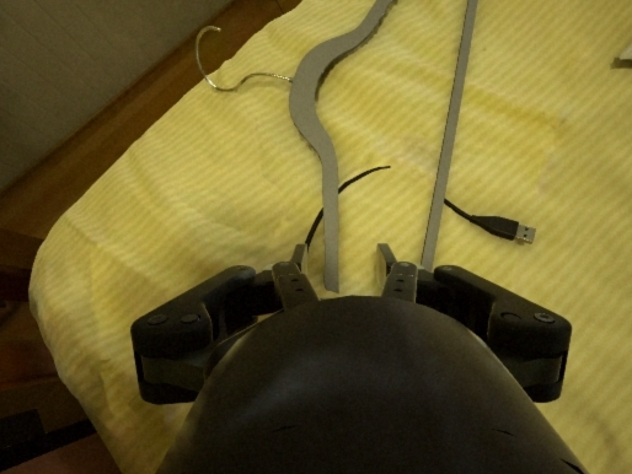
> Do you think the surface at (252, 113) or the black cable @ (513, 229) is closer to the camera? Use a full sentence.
When the surface at (252, 113) and the black cable @ (513, 229) are compared by distance to the camera, the closer is the black cable @ (513, 229).
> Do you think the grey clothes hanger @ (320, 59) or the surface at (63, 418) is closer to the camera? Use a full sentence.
When the grey clothes hanger @ (320, 59) and the surface at (63, 418) are compared by distance to the camera, the closer is the grey clothes hanger @ (320, 59).
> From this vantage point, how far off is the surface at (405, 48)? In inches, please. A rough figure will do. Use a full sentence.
The range from the camera to the surface at (405, 48) is 11 inches.
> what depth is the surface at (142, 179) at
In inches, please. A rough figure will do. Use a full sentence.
The depth of the surface at (142, 179) is 11 inches.
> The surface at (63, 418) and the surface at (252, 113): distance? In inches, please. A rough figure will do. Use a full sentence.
The vector from the surface at (63, 418) to the surface at (252, 113) has a length of 49 inches.
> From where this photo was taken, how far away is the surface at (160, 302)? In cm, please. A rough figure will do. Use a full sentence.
The distance between the lens and the surface at (160, 302) is 25 centimetres.
